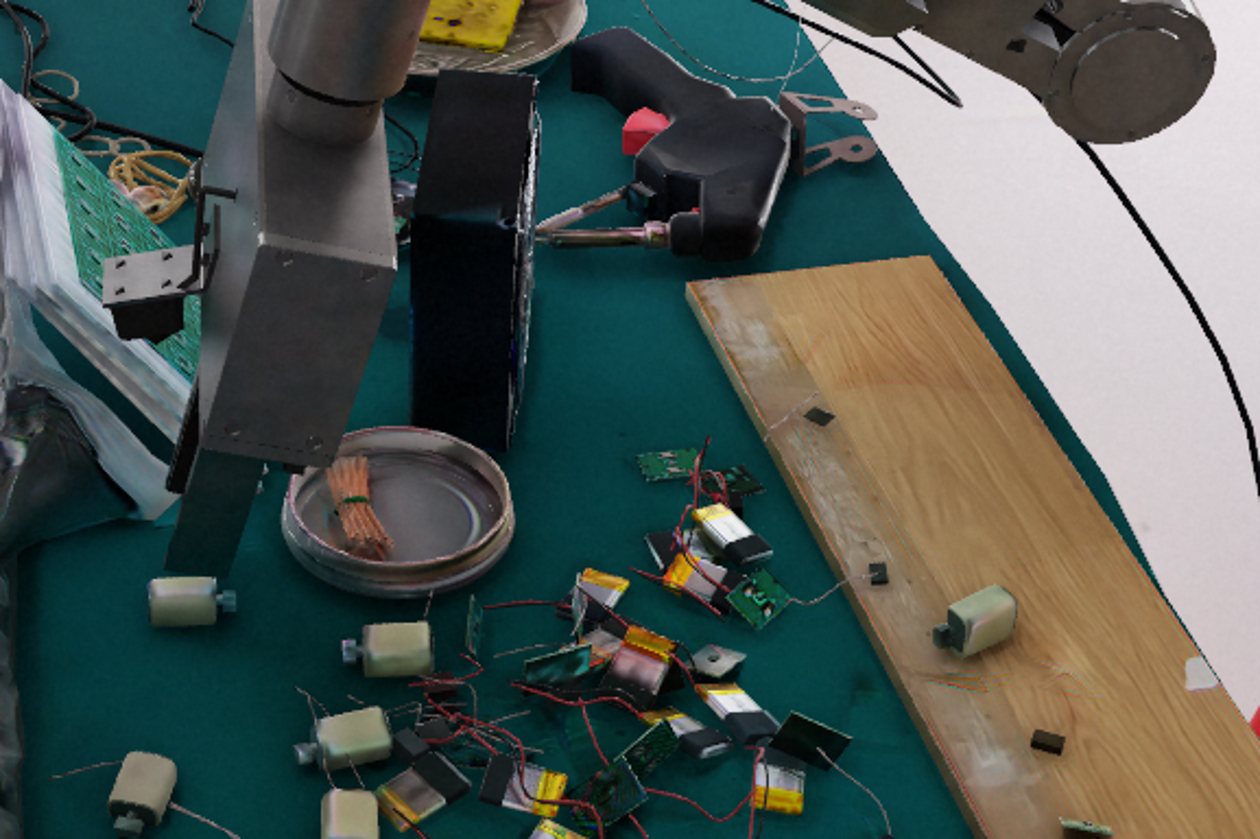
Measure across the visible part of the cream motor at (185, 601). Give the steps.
Physical span ≈ 3.3 cm
Endpoints: (146, 601), (235, 601)
Apparent span = 235 - 146 = 89 px
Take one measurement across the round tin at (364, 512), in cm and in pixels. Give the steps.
Physical span ≈ 9.0 cm
Endpoints: (281, 512), (512, 512)
Apparent span = 512 - 281 = 231 px
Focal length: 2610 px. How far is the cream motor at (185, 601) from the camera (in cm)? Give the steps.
Distance from the camera = focal length * physical span / apparent span = 2610 * 3.3 / 89 = 96.8 cm
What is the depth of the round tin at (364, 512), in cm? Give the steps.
Distance from the camera = focal length * physical span / apparent span = 2610 * 9.0 / 231 = 101.7 cm
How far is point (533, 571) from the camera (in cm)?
102.1
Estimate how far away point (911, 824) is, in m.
0.924
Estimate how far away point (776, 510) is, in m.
1.063
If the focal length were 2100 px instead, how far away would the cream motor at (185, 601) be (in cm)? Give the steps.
Distance from the camera = focal length * physical span / apparent span = 2100 * 3.3 / 89 = 77.9 cm
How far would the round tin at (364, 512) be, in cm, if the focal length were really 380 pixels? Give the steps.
Distance from the camera = focal length * physical span / apparent span = 380 * 9.0 / 231 = 14.8 cm
